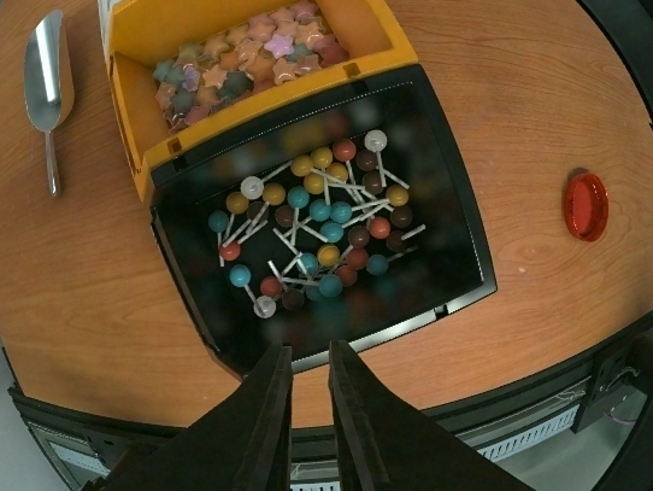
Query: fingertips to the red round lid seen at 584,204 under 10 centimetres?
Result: no
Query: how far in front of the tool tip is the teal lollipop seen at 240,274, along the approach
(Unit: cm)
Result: Depth-wise, along the approach, the teal lollipop seen at 240,274 lies in front of the fingers by 10 centimetres.
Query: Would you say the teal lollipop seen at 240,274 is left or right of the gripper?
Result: To center on the teal lollipop seen at 240,274, the arm must translate left.
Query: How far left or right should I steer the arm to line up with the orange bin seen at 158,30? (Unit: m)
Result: Measured left/right from the fingertips, the orange bin seen at 158,30 sits 0.10 metres to the left.
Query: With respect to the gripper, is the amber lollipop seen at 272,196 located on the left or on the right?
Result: Horizontally, the amber lollipop seen at 272,196 is offset from the gripper to the left.
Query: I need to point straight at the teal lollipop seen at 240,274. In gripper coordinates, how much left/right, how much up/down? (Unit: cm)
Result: To center the teal lollipop seen at 240,274 on the tool axis, the gripper moves 5 centimetres to the left and 2 centimetres down.
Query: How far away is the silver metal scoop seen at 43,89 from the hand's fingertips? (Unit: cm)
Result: The distance from the fingertips to the silver metal scoop seen at 43,89 is 33 centimetres.
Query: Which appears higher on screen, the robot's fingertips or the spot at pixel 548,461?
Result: The robot's fingertips are higher in the image.
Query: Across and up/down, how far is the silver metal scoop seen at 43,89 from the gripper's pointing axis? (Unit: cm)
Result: The alignment correction needed for the silver metal scoop seen at 43,89 in gripper coordinates is 25 centimetres to the left and 14 centimetres up.
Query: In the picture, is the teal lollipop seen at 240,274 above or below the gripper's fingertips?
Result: The teal lollipop seen at 240,274 appears above the gripper's fingertips in the picture.
